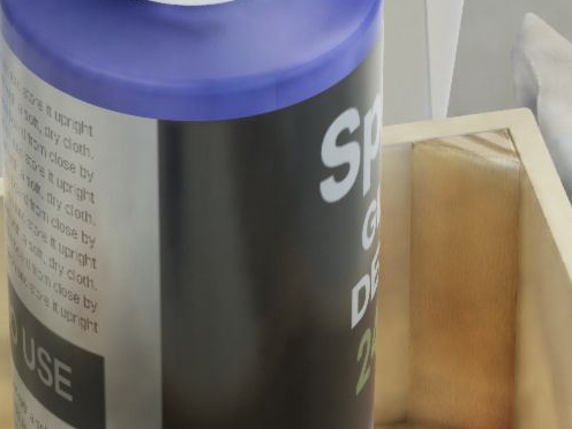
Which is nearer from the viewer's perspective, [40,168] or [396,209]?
[40,168]

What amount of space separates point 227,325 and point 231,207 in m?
0.019

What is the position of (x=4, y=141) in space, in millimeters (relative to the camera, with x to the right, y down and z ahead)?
(-37, -10, 575)

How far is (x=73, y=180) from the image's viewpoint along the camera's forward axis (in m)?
0.560

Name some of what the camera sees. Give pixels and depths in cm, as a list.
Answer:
- spray bottle [152,296]: 56.6 cm

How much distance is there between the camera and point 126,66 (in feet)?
1.798

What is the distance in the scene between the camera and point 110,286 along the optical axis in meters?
0.567

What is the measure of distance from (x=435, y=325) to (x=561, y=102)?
0.132 feet

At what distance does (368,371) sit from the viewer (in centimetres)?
59.6

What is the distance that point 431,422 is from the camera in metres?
0.703

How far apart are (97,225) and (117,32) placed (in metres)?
0.027

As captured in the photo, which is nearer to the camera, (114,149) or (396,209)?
(114,149)

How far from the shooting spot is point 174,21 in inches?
21.70

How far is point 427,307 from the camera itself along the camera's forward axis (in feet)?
2.258

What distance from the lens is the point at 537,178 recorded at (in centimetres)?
66.1

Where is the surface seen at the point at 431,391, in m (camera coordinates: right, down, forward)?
(0.023, 0.028, 0.699)
